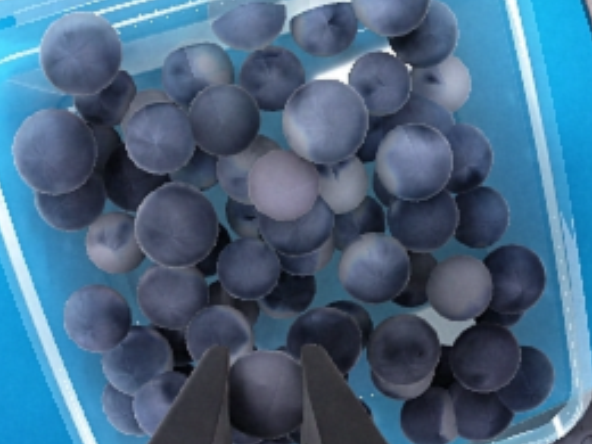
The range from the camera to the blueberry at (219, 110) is 12.8 centimeters.
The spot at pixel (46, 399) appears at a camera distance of 17.3 centimeters.
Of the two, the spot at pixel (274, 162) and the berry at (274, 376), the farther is the spot at pixel (274, 162).
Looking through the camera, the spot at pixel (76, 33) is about 11.7 centimeters away.
